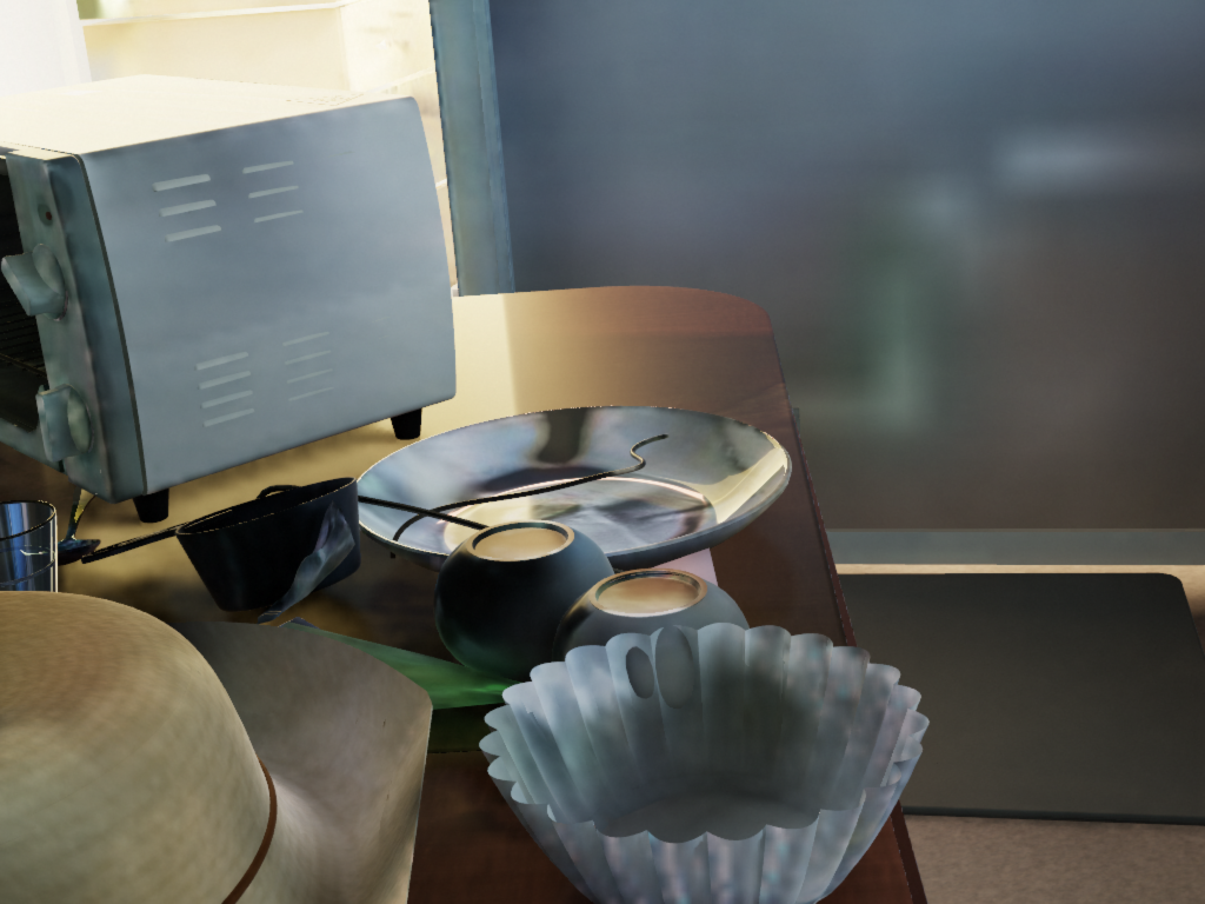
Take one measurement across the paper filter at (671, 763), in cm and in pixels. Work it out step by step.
Real size ≈ 13.2 cm
Endpoints: (489, 763), (916, 763)
Size in pixels = 916 - 489 = 427 px
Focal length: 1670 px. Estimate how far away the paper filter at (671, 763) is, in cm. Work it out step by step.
Distance = focal length × real size / size in pixels = 1670 × 13.2 / 427 = 51.6 cm
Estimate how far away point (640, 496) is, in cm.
86.9
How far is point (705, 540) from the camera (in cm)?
75.2
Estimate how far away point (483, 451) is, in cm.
91.6
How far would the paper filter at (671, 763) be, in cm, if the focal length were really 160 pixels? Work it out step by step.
Distance = focal length × real size / size in pixels = 160 × 13.2 / 427 = 4.9 cm
